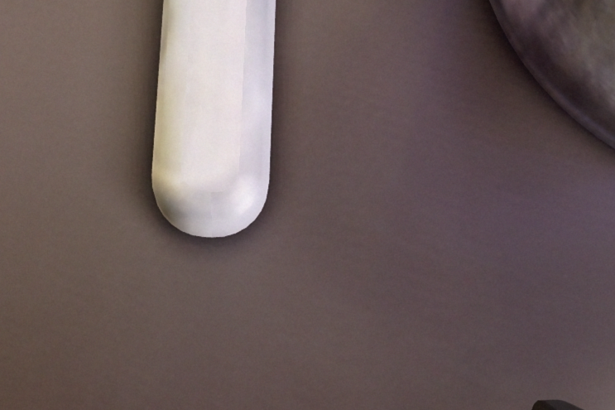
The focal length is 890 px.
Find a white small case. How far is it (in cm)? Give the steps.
Pixel: (225, 100)
Edges: (159, 71), (273, 75)
Size in pixels = √((273 - 159)² + (75 - 71)²) = 114 px
Real size ≈ 2.3 cm
Depth = focal length · real size / size in pixels = 890 · 2.3 / 114 = 18.0 cm
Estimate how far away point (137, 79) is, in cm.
19.0
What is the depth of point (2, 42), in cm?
19.1
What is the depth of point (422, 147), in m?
0.19
